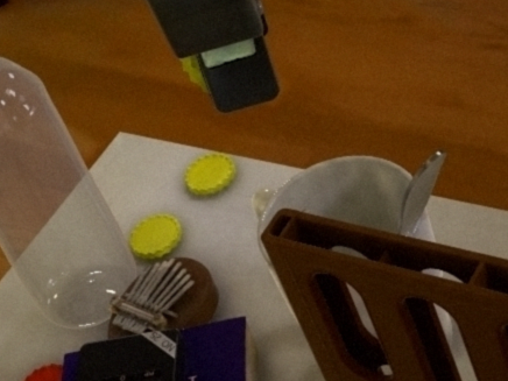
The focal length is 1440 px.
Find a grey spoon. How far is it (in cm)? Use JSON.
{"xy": [421, 196], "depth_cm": 62.1}
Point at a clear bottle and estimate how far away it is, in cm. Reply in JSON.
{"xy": [43, 206], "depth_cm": 77.0}
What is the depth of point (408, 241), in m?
0.460
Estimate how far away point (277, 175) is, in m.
0.877
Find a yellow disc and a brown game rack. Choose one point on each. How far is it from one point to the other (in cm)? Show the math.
Yellow disc: pixel (207, 170), depth ~ 89.6 cm
Brown game rack: pixel (401, 291), depth ~ 45.6 cm
Difference in the image plane ~ 4.6 cm
Depth difference = 89.6 - 45.6 = 44.0 cm
Distance = sqrt(difference in the image plane**2 + depth difference**2) = sqrt(4.6**2 + 44.0**2) = 44.2 cm
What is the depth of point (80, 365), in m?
0.737
